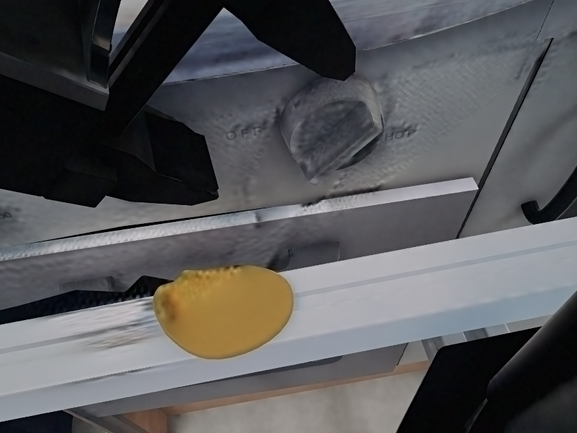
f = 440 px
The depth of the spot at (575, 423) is 4.0 cm.
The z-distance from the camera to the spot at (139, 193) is 12.9 cm.
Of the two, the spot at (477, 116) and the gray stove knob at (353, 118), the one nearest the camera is the gray stove knob at (353, 118).
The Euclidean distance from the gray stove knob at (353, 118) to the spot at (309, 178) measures 3.0 cm.
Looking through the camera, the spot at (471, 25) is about 16.5 cm away.
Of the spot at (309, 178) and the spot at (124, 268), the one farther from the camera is the spot at (124, 268).
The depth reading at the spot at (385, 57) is 16.9 cm.
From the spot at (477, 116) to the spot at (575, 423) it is 18.6 cm.
